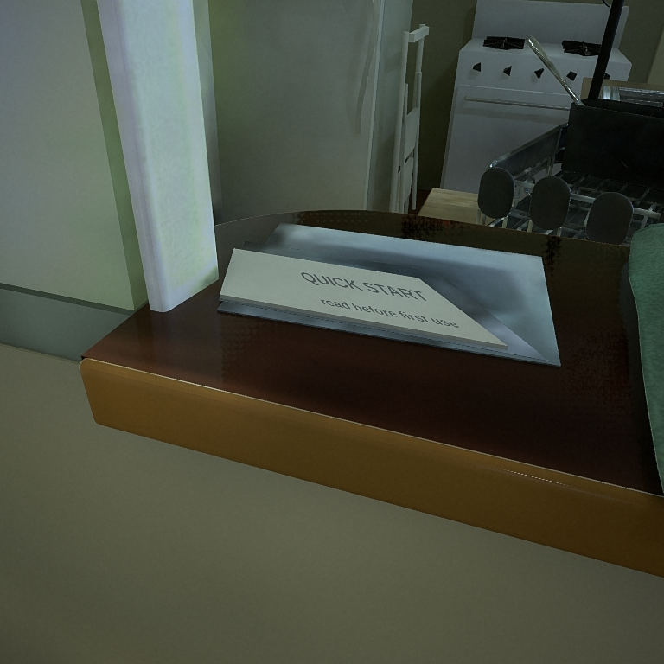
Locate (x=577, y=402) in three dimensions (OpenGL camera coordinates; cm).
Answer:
(10.6, -3.0, -24.7)

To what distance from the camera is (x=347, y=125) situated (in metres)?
2.482

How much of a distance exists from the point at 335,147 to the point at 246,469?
239.3 cm

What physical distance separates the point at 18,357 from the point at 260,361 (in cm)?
17.1

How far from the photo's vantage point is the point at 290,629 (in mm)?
405

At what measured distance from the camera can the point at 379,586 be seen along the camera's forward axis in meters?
0.349

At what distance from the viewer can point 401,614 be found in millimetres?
357

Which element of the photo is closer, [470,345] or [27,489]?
[470,345]

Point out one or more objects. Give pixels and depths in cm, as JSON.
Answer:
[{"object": "silver utensil", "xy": [540, 54], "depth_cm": 83.4}, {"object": "dish rack", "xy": [603, 225], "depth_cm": 57.2}, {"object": "papers", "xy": [408, 271], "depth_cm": 34.6}]

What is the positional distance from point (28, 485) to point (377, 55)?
230.1cm

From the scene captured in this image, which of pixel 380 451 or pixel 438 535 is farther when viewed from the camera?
pixel 438 535

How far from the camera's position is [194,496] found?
35.8 cm

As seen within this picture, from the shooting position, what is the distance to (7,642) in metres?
0.580

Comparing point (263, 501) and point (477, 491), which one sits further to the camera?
point (263, 501)

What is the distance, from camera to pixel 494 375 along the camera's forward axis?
26.1 cm

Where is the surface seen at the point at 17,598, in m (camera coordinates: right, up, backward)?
(-0.283, -0.240, -0.517)

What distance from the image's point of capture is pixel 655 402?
23.6 centimetres

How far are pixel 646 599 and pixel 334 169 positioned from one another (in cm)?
247.5
